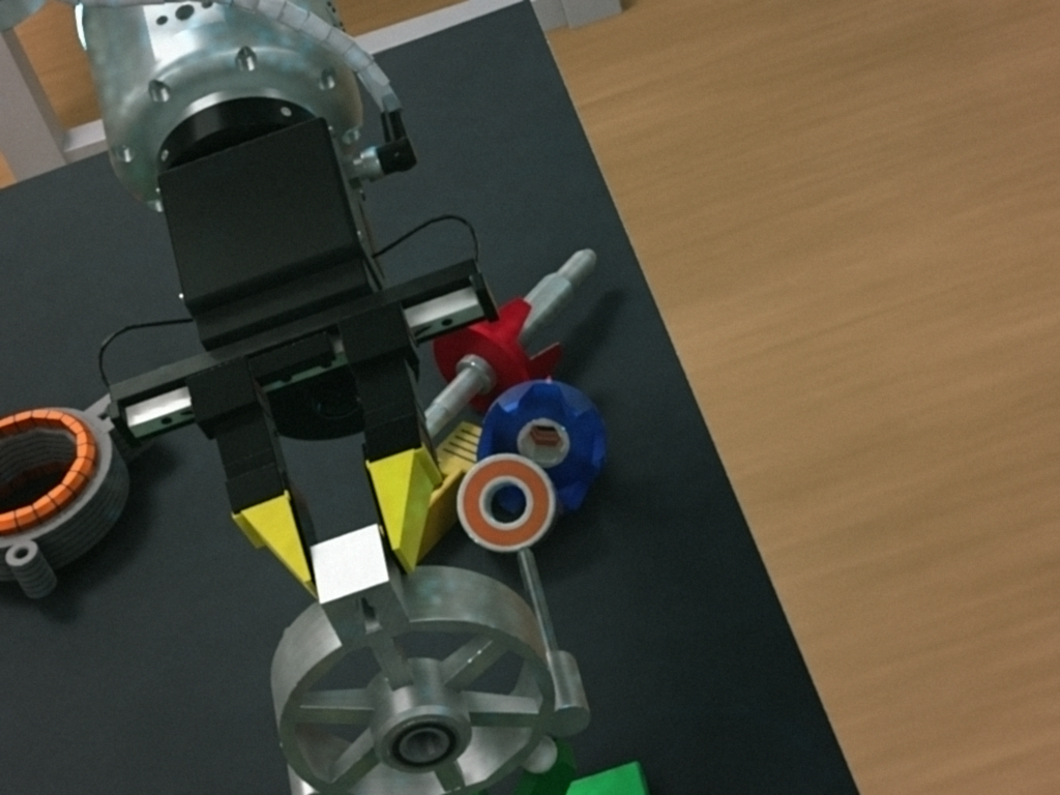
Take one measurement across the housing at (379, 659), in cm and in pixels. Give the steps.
Actual size ≈ 10.9 cm
Opposite edges: (273, 659), (574, 659)
Apparent size = 574 - 273 = 301 px
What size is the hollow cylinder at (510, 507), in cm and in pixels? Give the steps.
Actual size ≈ 4.5 cm
Opposite edges: (472, 468), (543, 540)
Apparent size = √((543 - 472)² + (540 - 468)²) = 101 px
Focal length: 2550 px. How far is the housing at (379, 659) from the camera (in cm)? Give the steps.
Depth = focal length · actual size / apparent size = 2550 · 10.9 / 301 = 92.3 cm
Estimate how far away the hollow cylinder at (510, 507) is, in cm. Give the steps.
Depth = focal length · actual size / apparent size = 2550 · 4.5 / 101 = 113.6 cm
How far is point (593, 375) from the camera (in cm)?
123.5
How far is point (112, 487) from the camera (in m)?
1.234
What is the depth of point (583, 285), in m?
1.284
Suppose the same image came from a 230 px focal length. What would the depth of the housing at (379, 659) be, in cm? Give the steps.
Depth = focal length · actual size / apparent size = 230 · 10.9 / 301 = 8.3 cm
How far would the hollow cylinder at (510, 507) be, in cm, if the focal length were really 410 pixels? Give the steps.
Depth = focal length · actual size / apparent size = 410 · 4.5 / 101 = 18.3 cm
